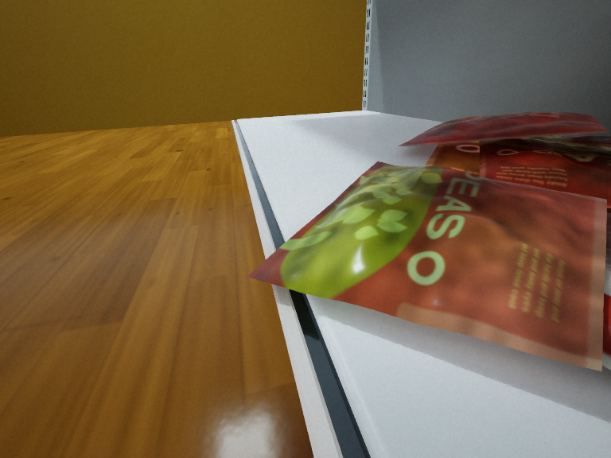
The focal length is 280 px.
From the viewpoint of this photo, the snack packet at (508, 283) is 0.08 m away.
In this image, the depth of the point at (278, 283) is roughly 0.11 m.
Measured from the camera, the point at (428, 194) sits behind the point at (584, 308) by 0.06 m.
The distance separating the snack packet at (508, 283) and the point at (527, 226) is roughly 0.03 m.
